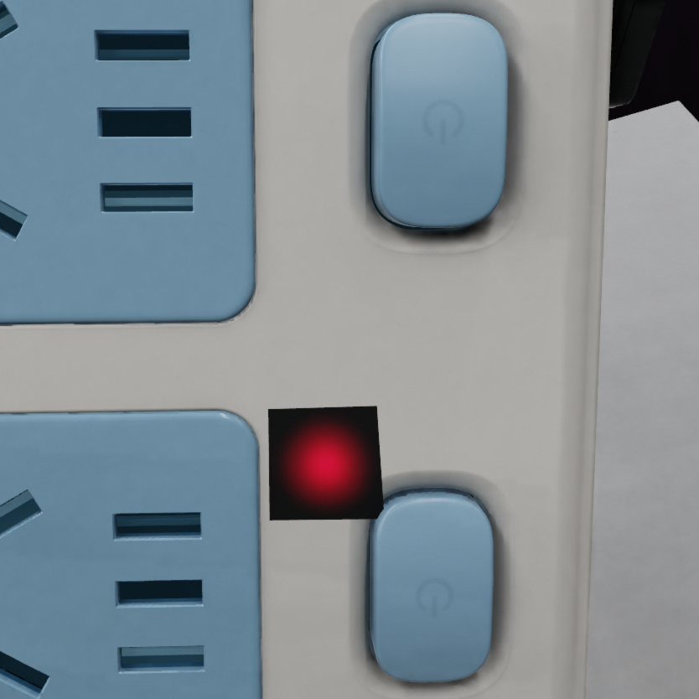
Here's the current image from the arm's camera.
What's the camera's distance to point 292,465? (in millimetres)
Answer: 91 millimeters.
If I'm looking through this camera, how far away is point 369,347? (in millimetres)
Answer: 91 millimeters.
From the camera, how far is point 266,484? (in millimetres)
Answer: 92 millimeters.
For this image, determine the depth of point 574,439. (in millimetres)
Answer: 94 millimeters.
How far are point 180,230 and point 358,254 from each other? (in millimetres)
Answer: 16 millimeters.
